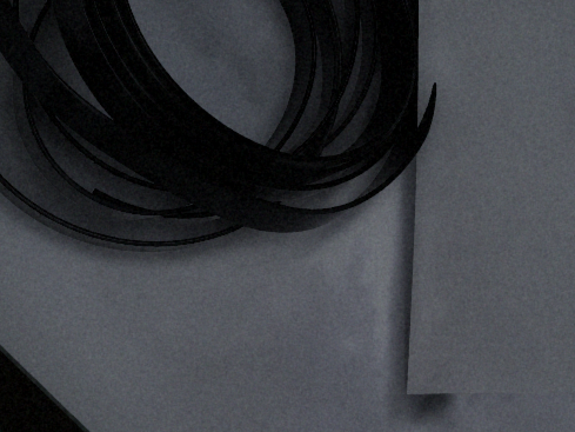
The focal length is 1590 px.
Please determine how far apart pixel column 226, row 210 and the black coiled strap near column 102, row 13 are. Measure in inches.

4.4

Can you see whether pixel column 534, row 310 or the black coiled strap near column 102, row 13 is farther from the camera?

pixel column 534, row 310

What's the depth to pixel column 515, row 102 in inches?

32.8

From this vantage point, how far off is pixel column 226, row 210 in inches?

30.1

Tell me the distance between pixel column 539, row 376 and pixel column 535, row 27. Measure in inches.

7.3

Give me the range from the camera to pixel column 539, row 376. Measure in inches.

33.2

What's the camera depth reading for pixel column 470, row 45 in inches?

32.4

